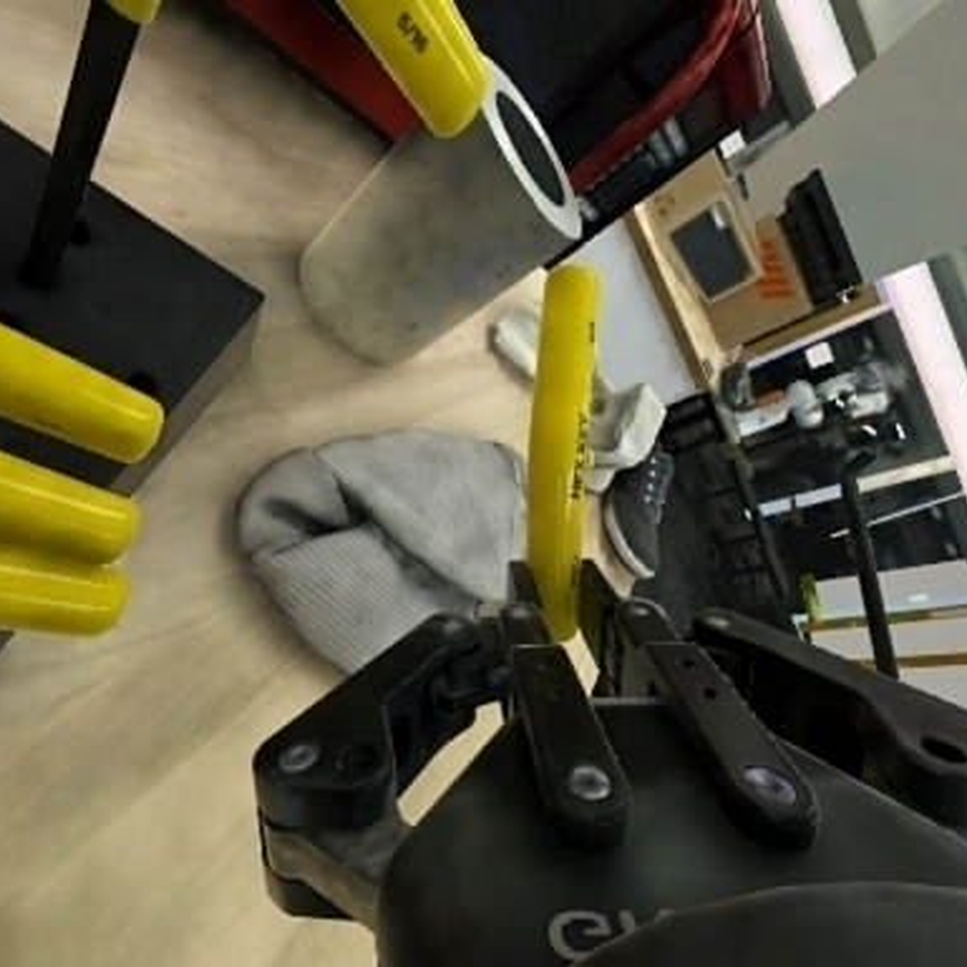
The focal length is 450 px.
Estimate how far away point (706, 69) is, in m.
0.347
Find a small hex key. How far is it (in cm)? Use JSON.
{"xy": [69, 512], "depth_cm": 7.8}
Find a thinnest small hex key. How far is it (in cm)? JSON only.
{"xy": [13, 577], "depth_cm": 7.5}
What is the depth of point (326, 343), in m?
0.294
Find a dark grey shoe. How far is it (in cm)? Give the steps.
Pixel: (648, 482)
Edge pixels: (596, 497), (659, 506)
Apparent span = √((659 - 596)² + (506 - 497)²) = 64 px
Real span ≈ 7.2 cm
Depth = focal length · real span / apparent span = 450 · 7.2 / 64 = 50.6 cm
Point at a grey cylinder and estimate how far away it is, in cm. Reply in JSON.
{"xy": [446, 230], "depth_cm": 23.3}
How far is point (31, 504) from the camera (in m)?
0.074
